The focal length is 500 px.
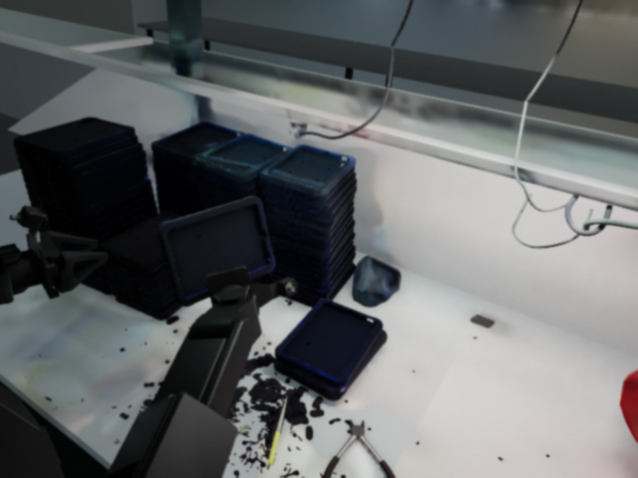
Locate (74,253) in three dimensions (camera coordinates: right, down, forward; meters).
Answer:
(-0.383, 0.023, 0.761)

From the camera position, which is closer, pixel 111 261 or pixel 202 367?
pixel 202 367

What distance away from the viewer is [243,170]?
105.6 cm

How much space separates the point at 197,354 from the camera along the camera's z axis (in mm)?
605

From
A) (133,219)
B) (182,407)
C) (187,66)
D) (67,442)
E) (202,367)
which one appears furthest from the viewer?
(67,442)

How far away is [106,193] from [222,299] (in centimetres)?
49.6

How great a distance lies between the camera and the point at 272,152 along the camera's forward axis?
3.780ft

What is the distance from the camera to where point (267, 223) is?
3.480 ft

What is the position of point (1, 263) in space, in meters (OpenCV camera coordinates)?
(-0.466, 0.036, 0.709)

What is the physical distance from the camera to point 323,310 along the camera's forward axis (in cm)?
106.1

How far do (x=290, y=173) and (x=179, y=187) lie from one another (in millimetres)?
288

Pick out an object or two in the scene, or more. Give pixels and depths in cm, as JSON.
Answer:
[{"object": "phone case", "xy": [243, 227], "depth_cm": 90.6}, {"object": "long straight rail", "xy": [117, 65], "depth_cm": 116.8}, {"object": "black case", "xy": [116, 263], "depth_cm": 101.7}]

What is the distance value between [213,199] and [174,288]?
0.323 meters

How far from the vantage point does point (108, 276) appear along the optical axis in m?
1.049

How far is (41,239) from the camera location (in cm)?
77.1

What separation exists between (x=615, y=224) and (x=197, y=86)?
821 millimetres

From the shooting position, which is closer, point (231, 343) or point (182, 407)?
point (182, 407)

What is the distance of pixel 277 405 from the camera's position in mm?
878
